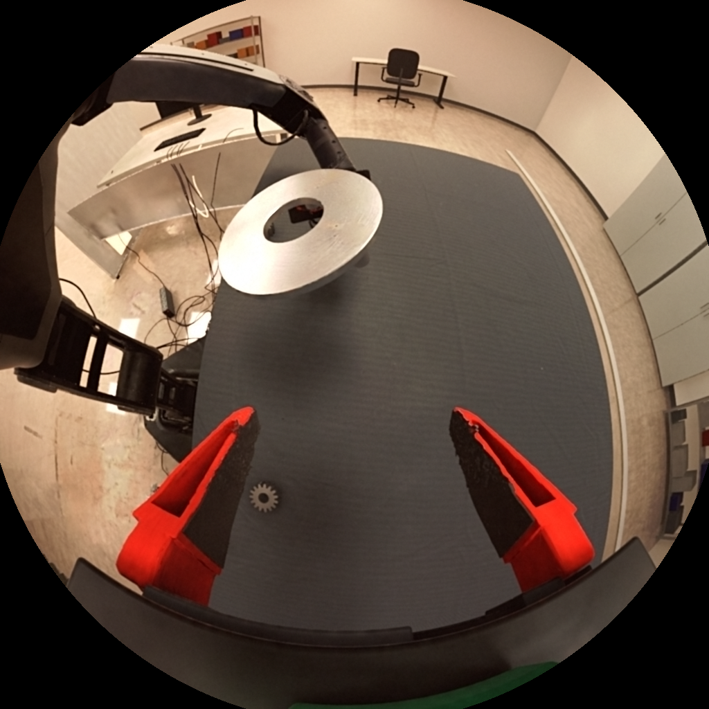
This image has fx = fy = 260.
Can you tell how far the silver carrier plate located at 348,210 is from the camera? Tell me briefly. -> Roughly 16.2 cm from the viewpoint.
Can you tell how far point 135,342 is from the camera? Tell me briefly. -> Roughly 46.1 cm from the viewpoint.
Can you tell how far the metal gear located at 266,506 is from the camera? Tell me briefly. -> Roughly 29.4 cm from the viewpoint.
Can you tell how far point 149,174 is from the camera? Tell me briefly. -> Roughly 78.0 cm from the viewpoint.
Can you tell how far point 596,449 is from the camera? Tell me briefly. -> Roughly 35.9 cm from the viewpoint.
